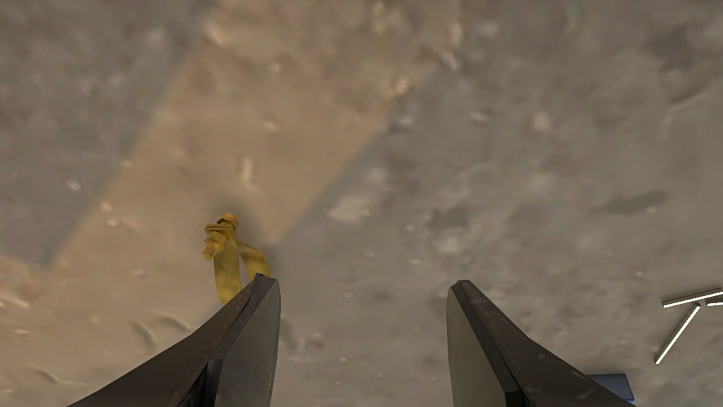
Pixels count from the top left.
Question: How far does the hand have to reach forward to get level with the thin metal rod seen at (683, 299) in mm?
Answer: 88

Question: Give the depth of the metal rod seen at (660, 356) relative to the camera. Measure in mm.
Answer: 345

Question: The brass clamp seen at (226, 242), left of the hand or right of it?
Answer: left

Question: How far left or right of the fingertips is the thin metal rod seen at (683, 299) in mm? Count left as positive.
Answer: -160

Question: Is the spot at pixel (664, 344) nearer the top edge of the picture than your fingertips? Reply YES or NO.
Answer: NO

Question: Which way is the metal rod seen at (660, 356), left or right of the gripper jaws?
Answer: right

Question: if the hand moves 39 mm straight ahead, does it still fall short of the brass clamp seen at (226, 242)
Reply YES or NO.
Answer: YES

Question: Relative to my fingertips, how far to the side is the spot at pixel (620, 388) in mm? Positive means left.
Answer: -143

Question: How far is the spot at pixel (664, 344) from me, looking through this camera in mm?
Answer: 342

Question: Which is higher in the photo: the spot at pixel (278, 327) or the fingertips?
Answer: the fingertips

